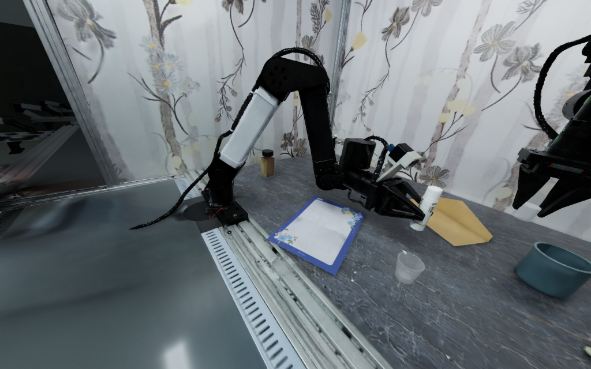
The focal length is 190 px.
Q: From the camera, how far is the small clear cup located at column 406, row 264 (centimetres)? No need to be exact. Leave out the unit.
A: 37
Q: Of the teal cup located at column 565, row 272 and the spice jar located at column 266, row 173, which is a longer way from the camera?
A: spice jar
Q: What's the range from the camera to the white letter located at column 311, row 241 (centimetres)? No need to be exact. Leave out the unit.
A: 44
Q: Is it the white glue stick located at column 429, row 200 or the surface at column 265, row 226 that's closer to the camera?
A: white glue stick located at column 429, row 200
Q: How far is the tan envelope located at column 454, row 230 from where the picture was taken (centimetres)? No need to be exact. Leave out the unit.
A: 51
Q: Please compare the surface at column 118, row 368 and the surface at column 521, row 22 and say which is nearer to the camera.
A: surface at column 118, row 368
